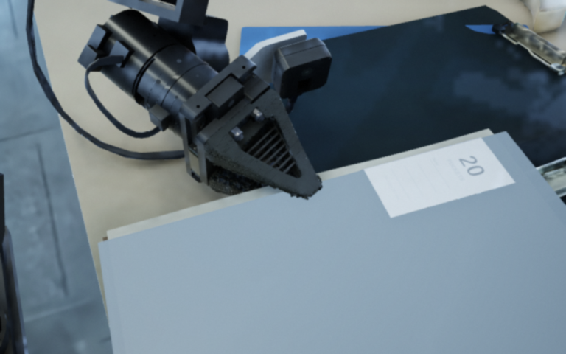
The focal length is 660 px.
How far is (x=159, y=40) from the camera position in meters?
0.500

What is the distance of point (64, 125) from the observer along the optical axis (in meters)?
0.626

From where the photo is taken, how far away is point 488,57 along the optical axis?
26.81 inches

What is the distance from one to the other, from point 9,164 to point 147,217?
1.247 m

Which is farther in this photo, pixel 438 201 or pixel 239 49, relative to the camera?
pixel 239 49

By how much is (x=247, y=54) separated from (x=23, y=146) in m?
1.362

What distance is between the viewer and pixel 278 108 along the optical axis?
47.4 cm

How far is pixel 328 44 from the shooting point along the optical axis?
0.693 meters

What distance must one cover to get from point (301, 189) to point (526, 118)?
0.257 metres

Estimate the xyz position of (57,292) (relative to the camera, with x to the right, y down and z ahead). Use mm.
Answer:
(-471, 241, 1391)

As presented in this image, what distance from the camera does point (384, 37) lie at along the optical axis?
707 millimetres

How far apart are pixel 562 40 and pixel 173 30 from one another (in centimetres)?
42.4

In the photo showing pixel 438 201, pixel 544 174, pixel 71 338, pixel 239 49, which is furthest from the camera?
pixel 71 338

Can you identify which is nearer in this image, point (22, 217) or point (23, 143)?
point (22, 217)

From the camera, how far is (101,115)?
63.6 centimetres

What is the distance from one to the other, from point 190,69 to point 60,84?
23.9 cm

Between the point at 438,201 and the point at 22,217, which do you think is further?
the point at 22,217

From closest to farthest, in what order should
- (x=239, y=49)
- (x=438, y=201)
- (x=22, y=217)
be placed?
(x=438, y=201)
(x=239, y=49)
(x=22, y=217)

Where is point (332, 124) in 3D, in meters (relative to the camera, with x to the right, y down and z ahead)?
(0.045, -0.048, 0.603)

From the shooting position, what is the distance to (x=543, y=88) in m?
0.634

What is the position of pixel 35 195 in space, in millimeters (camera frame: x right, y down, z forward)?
(-591, 43, 1583)

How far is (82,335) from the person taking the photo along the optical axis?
4.332 feet

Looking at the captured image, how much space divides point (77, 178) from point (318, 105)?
0.743 ft
